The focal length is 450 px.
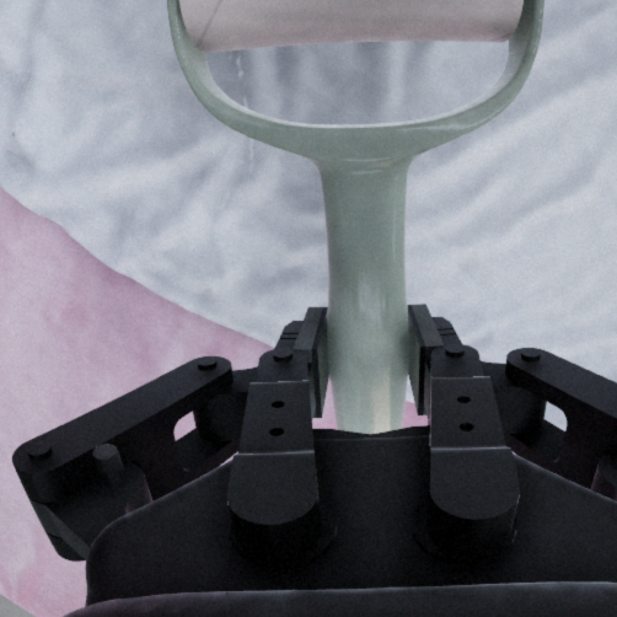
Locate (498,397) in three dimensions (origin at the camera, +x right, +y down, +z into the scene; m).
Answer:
(0.045, 0.023, 0.102)

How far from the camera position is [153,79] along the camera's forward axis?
7.59 inches

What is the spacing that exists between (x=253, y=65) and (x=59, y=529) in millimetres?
191

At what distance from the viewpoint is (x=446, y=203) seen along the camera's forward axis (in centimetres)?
20.2

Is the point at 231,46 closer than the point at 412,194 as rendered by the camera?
Yes

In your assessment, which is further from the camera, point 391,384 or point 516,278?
point 516,278

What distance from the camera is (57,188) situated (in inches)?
8.41

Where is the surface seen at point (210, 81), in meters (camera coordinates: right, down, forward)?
(-0.031, -0.067, 0.121)

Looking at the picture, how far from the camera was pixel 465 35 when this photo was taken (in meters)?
0.109

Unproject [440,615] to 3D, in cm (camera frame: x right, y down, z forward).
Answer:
(0.7, 1.9, 2.2)

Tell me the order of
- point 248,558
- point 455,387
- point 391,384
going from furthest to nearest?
1. point 391,384
2. point 455,387
3. point 248,558

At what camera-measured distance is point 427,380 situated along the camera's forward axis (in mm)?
116

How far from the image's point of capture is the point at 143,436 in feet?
0.287

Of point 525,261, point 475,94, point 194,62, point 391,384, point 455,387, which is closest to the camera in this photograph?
point 455,387

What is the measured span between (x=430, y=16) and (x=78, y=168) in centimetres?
19.3

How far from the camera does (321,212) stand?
0.681 ft

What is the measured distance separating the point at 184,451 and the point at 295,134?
0.280 feet

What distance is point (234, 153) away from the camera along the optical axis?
0.663 feet

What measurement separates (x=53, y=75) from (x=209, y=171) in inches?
4.31

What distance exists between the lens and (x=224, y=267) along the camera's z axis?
8.65 inches

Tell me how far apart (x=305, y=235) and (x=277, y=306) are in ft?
0.127

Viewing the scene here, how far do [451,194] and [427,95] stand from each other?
0.161 ft

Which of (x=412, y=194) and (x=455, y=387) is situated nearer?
(x=455, y=387)
